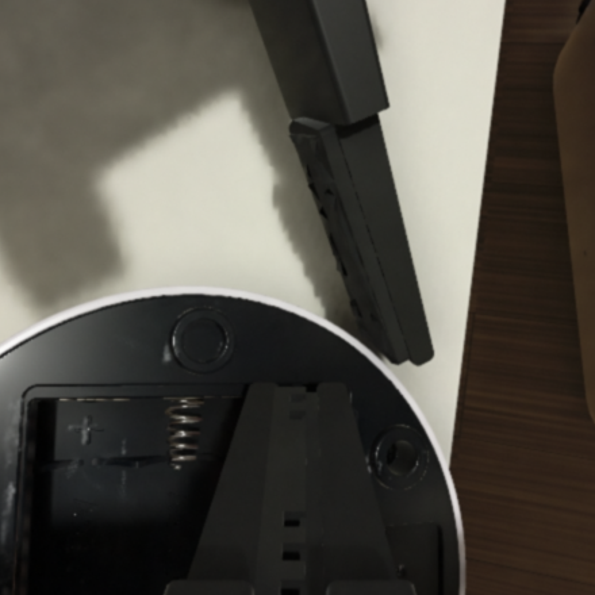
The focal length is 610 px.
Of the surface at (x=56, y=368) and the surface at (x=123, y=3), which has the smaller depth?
the surface at (x=56, y=368)
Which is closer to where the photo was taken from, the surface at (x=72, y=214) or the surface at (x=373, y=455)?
the surface at (x=373, y=455)
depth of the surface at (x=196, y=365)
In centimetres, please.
8.5 cm
